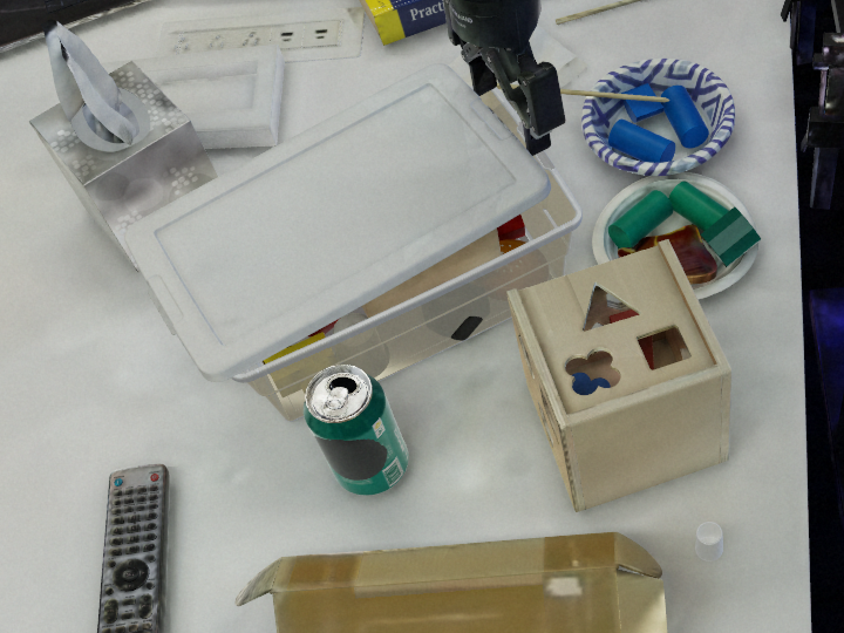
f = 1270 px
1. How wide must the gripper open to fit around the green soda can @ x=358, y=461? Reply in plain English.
A gripper closing on the green soda can @ x=358, y=461 needs an opening of about 6.4 cm.
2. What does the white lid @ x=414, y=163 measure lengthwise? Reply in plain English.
The estimated length of the white lid @ x=414, y=163 is 33.8 cm.
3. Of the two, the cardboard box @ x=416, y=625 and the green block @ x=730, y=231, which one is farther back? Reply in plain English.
Comparing the cardboard box @ x=416, y=625 with the green block @ x=730, y=231, the object at greater depth is the green block.
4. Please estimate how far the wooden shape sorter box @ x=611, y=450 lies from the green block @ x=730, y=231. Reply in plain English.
The direct distance between the wooden shape sorter box @ x=611, y=450 and the green block @ x=730, y=231 works out to 26.7 cm.
